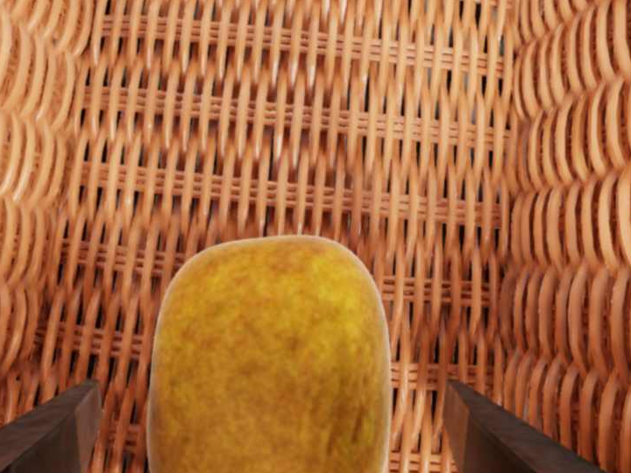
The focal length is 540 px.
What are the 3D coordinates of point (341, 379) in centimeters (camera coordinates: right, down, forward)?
(0.5, 2.8, 10.9)

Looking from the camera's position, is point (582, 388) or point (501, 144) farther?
point (501, 144)

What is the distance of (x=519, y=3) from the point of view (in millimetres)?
165

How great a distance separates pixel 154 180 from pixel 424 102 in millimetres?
81

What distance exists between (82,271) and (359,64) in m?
0.099

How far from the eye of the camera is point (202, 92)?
15.4 centimetres

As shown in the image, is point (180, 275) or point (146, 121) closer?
point (180, 275)

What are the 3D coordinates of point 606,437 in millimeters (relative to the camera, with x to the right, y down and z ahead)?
(61, 42, 118)

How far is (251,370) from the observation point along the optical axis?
0.105 metres

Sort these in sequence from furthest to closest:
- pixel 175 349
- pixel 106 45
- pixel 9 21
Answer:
1. pixel 106 45
2. pixel 9 21
3. pixel 175 349

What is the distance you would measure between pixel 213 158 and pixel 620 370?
112mm

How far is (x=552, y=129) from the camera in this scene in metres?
0.146

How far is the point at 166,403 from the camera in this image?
0.109 metres

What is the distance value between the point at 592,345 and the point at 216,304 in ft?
0.274

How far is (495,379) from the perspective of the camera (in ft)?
0.492

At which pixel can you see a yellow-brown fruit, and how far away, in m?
[268,338], 0.105 m

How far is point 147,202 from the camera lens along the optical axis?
0.488 ft

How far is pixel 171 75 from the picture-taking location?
154mm
